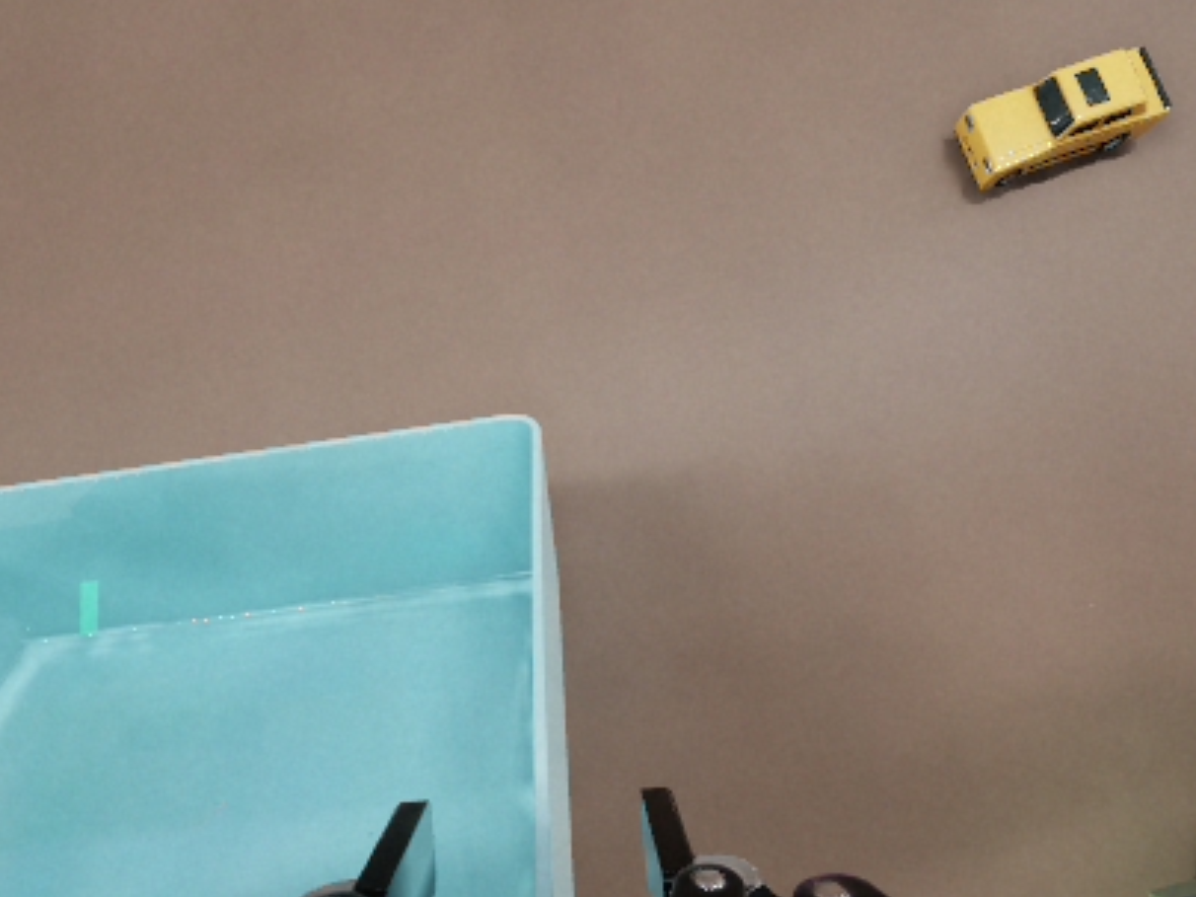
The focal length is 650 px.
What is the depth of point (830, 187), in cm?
41.4
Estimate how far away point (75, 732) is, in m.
0.318
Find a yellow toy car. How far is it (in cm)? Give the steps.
Location: (1031, 119)
Endpoints: (1048, 74), (1076, 156)
Apparent span = √((1076 − 1048)² + (156 − 74)²) = 87 px
True span ≈ 5.1 cm
Depth = focal length × true span ÷ apparent span = 650 × 5.1 ÷ 87 = 38.1 cm
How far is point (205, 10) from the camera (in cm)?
44.3
